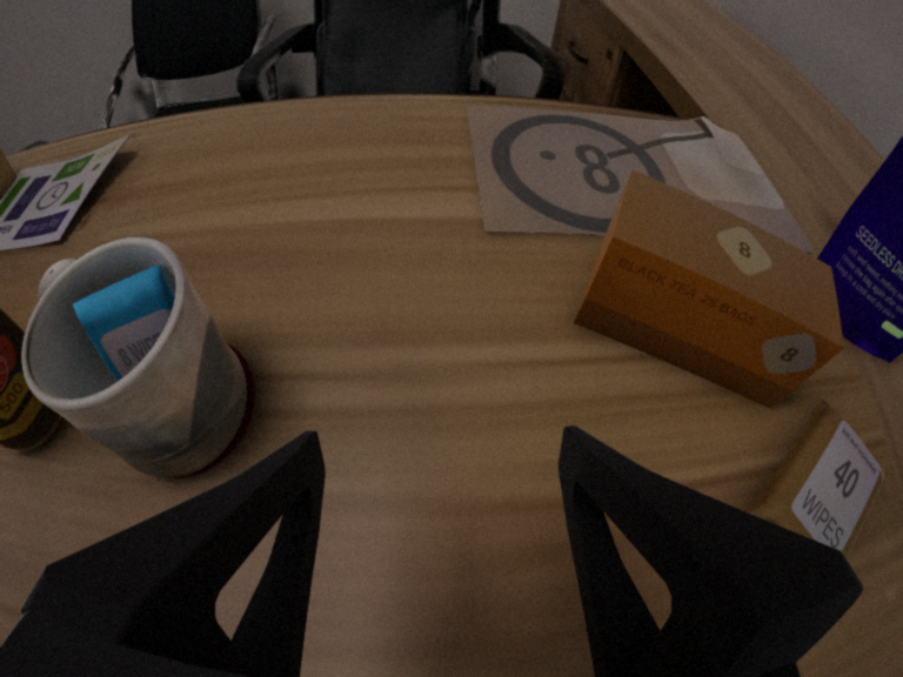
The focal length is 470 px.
the white mug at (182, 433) depth estimate (millimetres): 187
the point at (901, 249) z distance from camera (millimetres): 241
the point at (687, 161) distance from fingertips (millimetres): 425
TCP line-up move for the orange box located at (747, 286) (millimetres; count left and down as positive): -162, -5
the white mug L/R of the jaws: left
